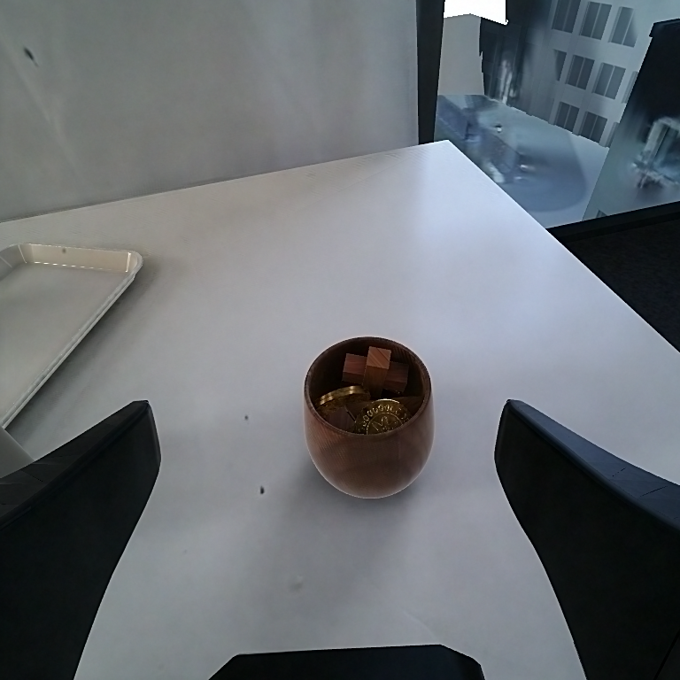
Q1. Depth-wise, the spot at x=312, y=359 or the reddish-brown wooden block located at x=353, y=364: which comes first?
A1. the reddish-brown wooden block located at x=353, y=364

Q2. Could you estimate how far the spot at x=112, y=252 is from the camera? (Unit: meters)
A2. ~0.434 m

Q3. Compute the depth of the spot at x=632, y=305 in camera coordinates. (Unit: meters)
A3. ~1.360 m

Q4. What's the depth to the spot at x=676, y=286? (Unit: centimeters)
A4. ~140.3 cm

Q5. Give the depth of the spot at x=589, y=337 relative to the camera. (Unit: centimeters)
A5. ~33.3 cm

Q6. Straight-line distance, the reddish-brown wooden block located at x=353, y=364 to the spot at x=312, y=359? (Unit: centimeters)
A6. ~10.8 cm

